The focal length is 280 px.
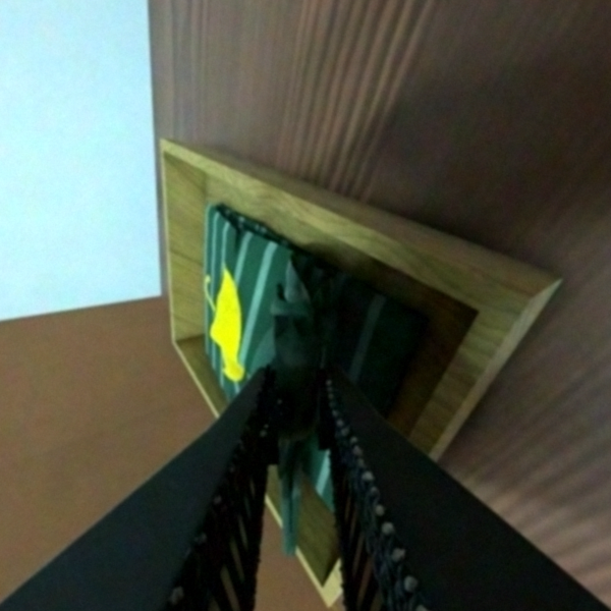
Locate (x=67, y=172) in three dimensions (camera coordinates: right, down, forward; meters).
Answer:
(-0.277, -0.157, 0.344)

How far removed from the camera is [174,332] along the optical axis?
32.5 centimetres

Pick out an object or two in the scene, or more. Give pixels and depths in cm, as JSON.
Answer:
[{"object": "box", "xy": [470, 336], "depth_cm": 7.4}]

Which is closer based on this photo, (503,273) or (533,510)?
(503,273)

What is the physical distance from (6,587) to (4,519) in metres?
0.050

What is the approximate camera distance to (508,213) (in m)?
0.095

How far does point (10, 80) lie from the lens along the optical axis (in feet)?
0.926

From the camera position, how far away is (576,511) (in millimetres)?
95

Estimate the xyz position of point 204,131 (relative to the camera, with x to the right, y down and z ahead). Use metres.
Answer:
(-0.090, -0.157, 0.259)

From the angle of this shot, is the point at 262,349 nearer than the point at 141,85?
Yes

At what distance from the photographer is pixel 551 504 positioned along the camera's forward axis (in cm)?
10.1

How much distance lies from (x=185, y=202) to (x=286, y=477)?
238 millimetres

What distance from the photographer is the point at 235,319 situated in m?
0.194

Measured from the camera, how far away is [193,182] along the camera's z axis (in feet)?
0.851

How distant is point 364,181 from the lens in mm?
137

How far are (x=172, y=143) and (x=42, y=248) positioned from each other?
28.6 centimetres

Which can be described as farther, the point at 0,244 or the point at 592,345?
the point at 0,244

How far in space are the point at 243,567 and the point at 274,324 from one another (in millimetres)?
58
